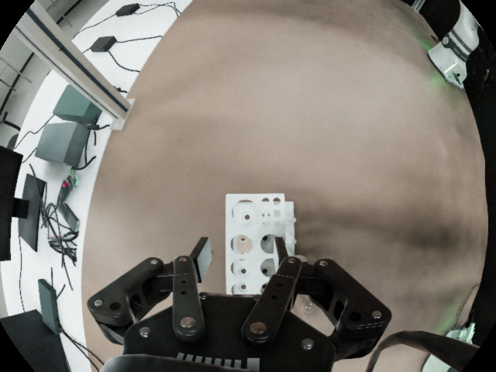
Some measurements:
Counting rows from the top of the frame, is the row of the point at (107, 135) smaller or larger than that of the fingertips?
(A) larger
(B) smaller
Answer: B
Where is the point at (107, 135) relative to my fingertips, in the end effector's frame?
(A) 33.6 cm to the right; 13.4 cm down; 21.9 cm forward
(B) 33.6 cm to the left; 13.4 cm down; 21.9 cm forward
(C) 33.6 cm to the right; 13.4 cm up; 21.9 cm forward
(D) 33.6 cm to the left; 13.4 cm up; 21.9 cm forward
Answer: D
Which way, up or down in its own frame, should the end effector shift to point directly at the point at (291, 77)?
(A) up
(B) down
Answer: A
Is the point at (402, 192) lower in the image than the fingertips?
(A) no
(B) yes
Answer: A
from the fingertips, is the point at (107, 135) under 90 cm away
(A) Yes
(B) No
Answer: A
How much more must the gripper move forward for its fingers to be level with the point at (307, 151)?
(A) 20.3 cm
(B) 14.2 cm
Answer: A
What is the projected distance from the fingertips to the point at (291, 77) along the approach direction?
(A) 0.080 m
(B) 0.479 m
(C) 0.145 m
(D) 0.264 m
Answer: D
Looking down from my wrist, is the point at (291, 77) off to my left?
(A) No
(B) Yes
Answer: A
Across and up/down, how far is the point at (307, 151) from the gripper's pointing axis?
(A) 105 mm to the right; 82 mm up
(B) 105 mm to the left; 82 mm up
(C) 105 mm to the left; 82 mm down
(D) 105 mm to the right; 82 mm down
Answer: A
